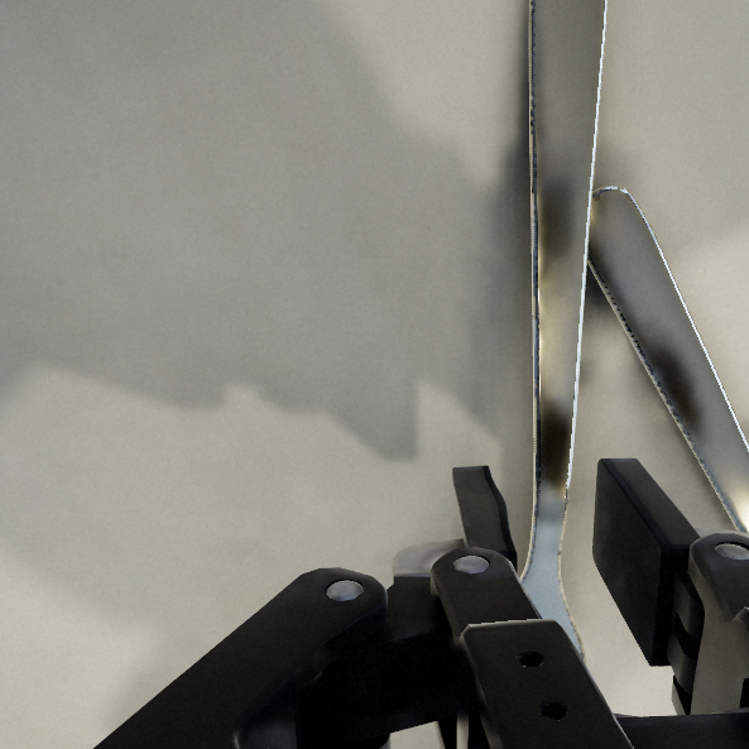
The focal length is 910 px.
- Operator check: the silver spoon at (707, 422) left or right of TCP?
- Right
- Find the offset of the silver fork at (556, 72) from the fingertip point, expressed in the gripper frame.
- 0.1 cm right, 7.7 cm up and 2.5 cm forward
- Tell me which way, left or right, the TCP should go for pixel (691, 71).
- Right
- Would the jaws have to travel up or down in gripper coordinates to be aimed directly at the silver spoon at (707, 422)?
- Up
